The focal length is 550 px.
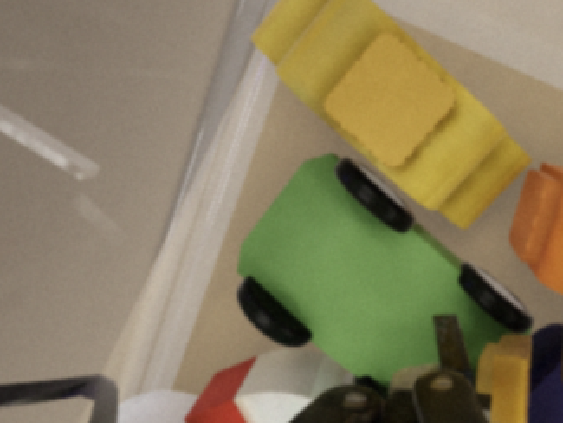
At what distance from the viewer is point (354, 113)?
0.146 m

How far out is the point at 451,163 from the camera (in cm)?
14.9

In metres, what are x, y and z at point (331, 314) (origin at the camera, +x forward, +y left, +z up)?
(0.178, -0.017, -0.034)

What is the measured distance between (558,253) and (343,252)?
65 millimetres

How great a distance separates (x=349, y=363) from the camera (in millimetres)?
181

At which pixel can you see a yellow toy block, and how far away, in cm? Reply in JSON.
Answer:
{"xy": [401, 122], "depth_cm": 14.3}

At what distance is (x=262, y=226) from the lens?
18.6cm

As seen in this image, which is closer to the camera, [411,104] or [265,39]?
[411,104]

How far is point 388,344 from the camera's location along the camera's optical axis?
0.575 feet

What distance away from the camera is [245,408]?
18.5 centimetres

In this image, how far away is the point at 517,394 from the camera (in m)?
0.143

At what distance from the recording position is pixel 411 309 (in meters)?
0.172

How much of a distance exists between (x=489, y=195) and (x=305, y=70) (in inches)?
2.76

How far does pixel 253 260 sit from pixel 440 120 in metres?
0.080

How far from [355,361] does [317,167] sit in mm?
65

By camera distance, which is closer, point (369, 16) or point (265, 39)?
point (369, 16)

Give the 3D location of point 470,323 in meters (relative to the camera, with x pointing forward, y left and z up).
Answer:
(0.168, -0.061, -0.036)
